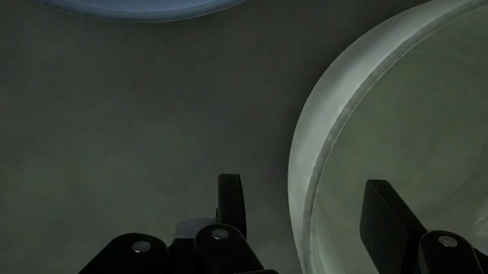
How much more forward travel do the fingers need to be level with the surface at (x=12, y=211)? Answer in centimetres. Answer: roughly 6 centimetres
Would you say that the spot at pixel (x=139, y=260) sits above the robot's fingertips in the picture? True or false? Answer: false
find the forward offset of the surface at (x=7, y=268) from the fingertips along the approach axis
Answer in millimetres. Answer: roughly 56 millimetres
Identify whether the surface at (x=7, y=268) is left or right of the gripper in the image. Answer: left
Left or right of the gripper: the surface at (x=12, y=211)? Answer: left
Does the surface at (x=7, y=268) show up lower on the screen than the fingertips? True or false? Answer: true
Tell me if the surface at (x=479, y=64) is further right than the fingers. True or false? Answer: true
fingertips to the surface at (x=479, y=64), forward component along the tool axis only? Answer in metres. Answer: roughly 0.08 metres
